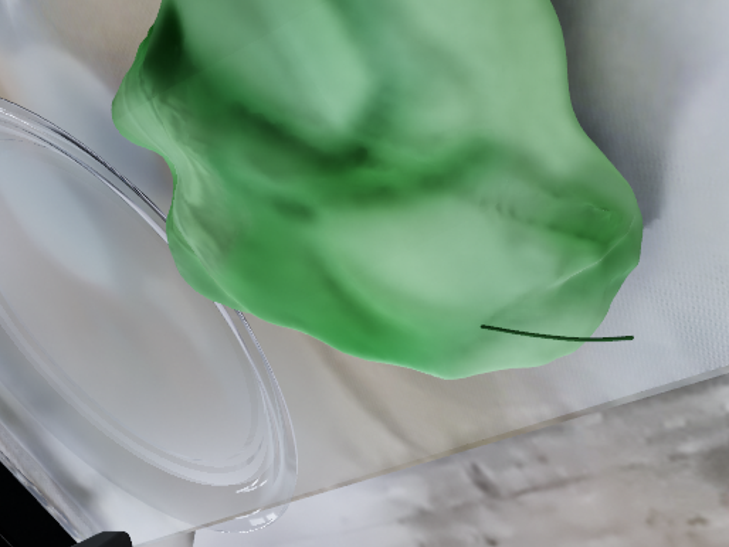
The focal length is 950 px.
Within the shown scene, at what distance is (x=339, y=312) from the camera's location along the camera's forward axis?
0.790ft

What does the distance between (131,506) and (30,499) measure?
0.284ft

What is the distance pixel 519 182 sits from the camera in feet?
0.713

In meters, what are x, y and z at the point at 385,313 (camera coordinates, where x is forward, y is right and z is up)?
(0.237, 0.006, -0.010)

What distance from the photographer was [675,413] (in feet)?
4.377

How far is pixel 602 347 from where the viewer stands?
0.949 feet

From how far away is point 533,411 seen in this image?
12.83 inches

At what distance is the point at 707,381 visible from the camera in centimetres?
126.6

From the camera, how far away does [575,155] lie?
0.220m

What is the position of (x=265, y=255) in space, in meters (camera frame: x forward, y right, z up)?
(0.238, -0.022, 0.004)

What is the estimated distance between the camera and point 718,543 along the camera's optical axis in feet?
4.676

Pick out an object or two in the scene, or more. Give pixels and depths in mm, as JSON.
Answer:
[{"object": "clear glass turntable plate", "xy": [132, 329], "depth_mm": 458}, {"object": "green cloth", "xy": [339, 20], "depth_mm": 210}]

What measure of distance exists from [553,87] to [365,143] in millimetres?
45
